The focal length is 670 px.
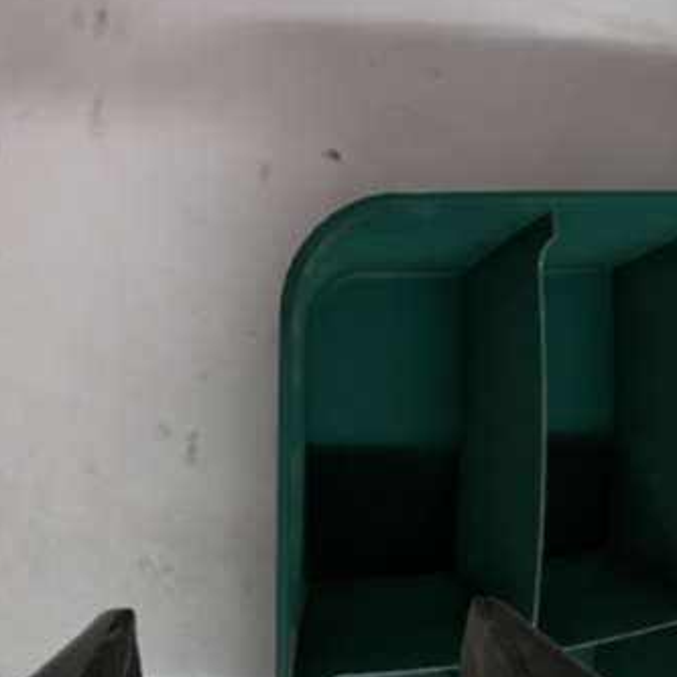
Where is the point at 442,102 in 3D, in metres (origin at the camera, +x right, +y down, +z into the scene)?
(0.038, -0.083, 0.228)

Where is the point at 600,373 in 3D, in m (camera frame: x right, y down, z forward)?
(0.095, 0.016, 0.235)

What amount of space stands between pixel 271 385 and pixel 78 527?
84 mm

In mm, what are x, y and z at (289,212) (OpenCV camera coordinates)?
(-16, -42, 222)

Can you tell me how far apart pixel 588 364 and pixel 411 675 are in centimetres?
13.0

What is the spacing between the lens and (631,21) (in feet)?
0.776

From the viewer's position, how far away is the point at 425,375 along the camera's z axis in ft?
0.745

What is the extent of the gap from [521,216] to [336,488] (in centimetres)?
11.3

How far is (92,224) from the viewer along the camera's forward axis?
215mm

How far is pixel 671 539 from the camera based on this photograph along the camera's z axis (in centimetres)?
19.4

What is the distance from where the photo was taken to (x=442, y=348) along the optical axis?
0.747 feet

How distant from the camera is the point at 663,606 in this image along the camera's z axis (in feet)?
0.593

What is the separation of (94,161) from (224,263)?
0.057 metres

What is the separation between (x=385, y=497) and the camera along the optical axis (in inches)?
8.93

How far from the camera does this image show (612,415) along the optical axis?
236 mm

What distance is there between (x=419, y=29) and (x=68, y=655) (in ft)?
0.742

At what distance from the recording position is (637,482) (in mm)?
218
